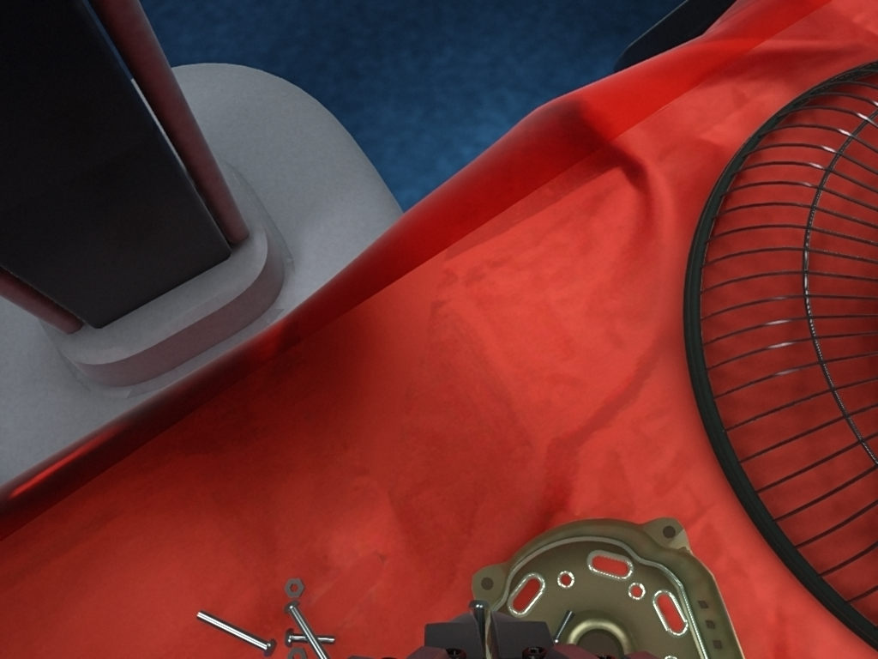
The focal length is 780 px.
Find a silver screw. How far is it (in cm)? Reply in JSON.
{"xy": [244, 634], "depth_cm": 26.1}
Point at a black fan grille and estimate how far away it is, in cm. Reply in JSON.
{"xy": [742, 492], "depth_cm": 27.1}
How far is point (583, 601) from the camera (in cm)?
26.5
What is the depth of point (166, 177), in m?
0.60
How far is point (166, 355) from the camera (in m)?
0.79
